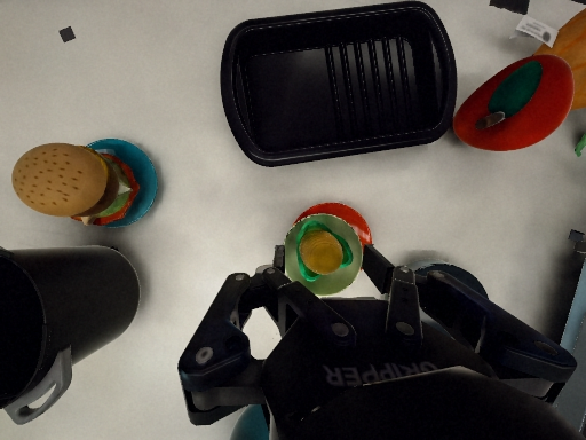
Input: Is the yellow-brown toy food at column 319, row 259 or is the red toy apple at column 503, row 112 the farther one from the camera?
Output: My answer is the red toy apple.
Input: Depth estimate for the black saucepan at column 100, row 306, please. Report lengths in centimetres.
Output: 16 centimeters, roughly.
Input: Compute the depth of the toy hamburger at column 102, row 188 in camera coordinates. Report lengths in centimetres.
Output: The depth is 17 centimeters.
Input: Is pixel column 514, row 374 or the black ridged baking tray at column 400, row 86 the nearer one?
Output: Pixel column 514, row 374.
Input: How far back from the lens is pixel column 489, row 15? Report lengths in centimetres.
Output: It's roughly 23 centimeters from the lens.
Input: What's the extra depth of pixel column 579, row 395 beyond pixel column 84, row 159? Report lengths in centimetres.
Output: 3 centimeters.
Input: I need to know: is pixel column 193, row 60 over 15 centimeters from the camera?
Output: Yes.
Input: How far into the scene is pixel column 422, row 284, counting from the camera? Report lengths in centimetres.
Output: I'd estimate 11 centimeters.
